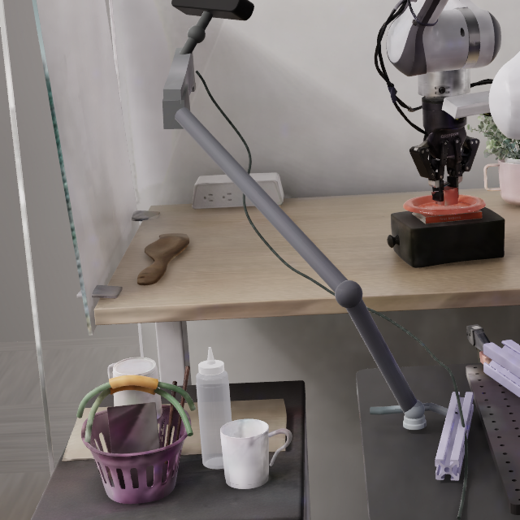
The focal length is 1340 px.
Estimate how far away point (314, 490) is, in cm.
304.2
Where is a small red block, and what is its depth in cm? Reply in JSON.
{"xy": [448, 201], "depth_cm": 227.9}
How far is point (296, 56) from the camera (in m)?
2.787
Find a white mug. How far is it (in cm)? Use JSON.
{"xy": [249, 468], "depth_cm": 195.5}
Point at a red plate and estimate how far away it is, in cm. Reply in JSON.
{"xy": [414, 205], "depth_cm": 231.6}
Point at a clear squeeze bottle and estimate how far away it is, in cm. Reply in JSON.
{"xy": [208, 407], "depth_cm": 201.2}
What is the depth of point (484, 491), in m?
1.534
